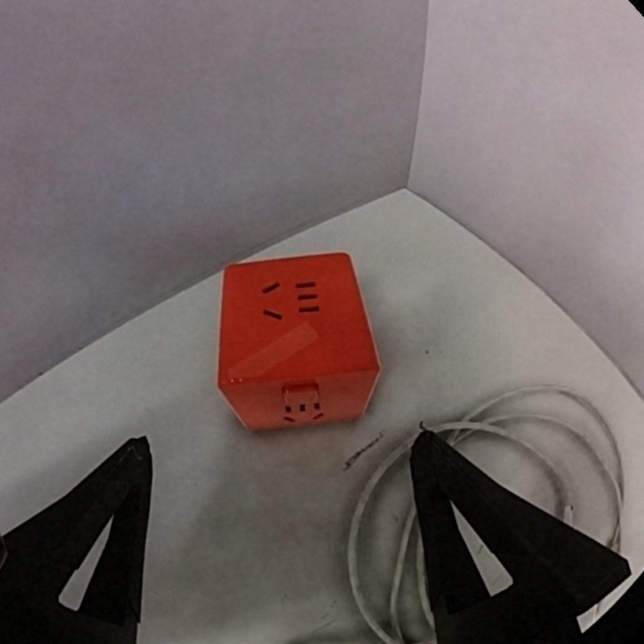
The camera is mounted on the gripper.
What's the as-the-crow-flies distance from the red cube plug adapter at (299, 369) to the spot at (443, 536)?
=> about 3 in
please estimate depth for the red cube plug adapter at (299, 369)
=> about 4 in
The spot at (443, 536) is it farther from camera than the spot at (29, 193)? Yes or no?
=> no
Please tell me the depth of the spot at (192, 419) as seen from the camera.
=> about 6 in
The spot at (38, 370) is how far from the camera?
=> about 7 in
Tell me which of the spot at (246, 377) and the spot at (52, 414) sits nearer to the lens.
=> the spot at (246, 377)
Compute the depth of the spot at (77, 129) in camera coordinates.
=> about 4 in
